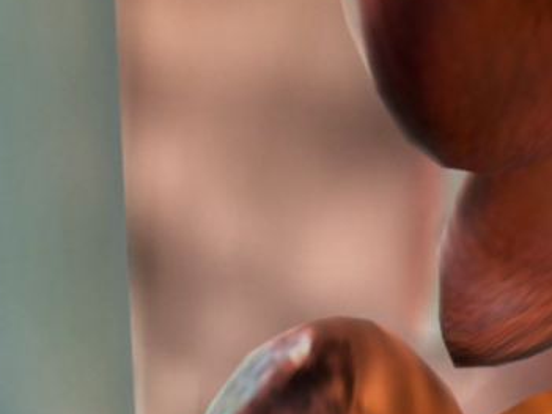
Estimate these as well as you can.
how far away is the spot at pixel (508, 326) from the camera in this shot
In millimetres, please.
93
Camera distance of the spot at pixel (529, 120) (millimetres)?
77
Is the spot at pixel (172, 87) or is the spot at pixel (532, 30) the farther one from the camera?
spot at pixel (172, 87)
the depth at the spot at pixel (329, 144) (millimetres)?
106
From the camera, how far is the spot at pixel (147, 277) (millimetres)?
118
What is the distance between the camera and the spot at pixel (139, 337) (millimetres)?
124
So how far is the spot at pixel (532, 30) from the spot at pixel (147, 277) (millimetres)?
63
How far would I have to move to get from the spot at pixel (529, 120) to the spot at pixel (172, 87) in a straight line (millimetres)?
42
